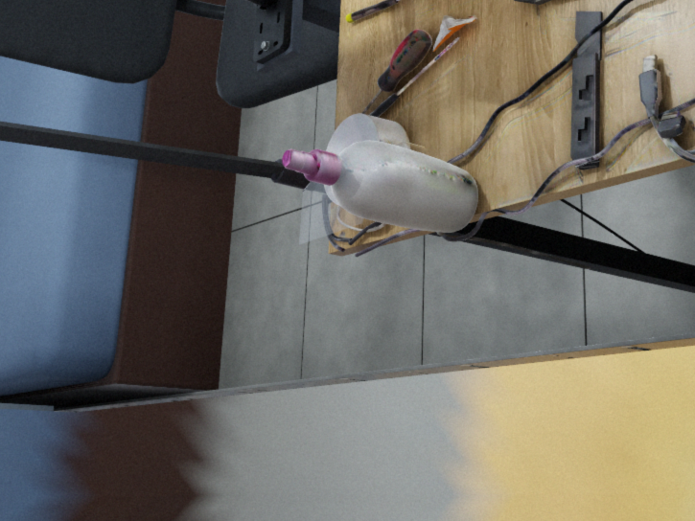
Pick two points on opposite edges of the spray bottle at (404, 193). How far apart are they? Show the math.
Physical size ≈ 6.7 cm
Edges: (396, 225), (415, 151)
Size in pixels = √((415 − 396)² + (225 − 151)²) = 76 px
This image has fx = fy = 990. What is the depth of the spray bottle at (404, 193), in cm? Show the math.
Distance from the camera = focal length × physical size / size in pixels = 990 × 6.7 / 76 = 87.3 cm
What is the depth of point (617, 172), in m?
0.781
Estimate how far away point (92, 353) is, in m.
2.424
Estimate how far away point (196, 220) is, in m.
2.686
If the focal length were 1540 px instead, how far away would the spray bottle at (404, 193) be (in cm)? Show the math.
Distance from the camera = focal length × physical size / size in pixels = 1540 × 6.7 / 76 = 135.8 cm
